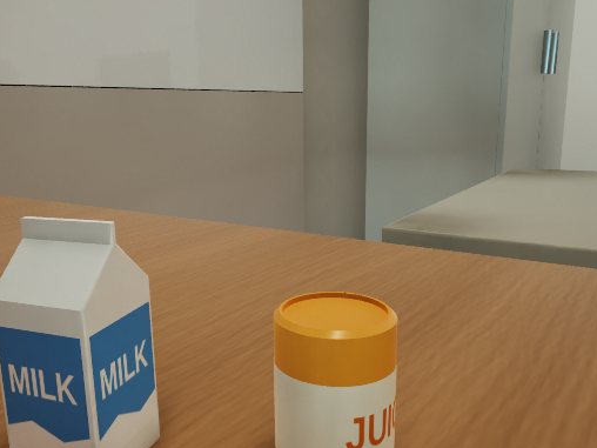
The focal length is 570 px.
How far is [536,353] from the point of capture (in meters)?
0.33

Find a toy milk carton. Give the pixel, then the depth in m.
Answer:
(73, 276), 0.195 m

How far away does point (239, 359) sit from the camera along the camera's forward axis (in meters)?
0.32

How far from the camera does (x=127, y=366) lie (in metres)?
0.21

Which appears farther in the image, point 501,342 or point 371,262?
point 371,262

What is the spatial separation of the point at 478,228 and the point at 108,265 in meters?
0.58

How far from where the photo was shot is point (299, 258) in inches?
20.70

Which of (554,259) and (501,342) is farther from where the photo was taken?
(554,259)

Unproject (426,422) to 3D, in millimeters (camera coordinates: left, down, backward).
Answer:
(-55, 87, -256)

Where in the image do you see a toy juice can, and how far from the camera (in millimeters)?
[327, 433], 186 millimeters

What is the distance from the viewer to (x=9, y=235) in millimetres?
627

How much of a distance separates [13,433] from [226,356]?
13.1 cm

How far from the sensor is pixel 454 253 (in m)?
0.54

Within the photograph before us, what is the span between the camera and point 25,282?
198 millimetres

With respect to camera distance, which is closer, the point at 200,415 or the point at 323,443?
the point at 323,443

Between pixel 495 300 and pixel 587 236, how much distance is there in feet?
1.01

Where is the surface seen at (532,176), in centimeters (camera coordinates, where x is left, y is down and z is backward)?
(-44.7, -9.0, -115.6)

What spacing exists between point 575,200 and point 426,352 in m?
0.66

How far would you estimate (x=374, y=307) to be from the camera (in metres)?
0.21
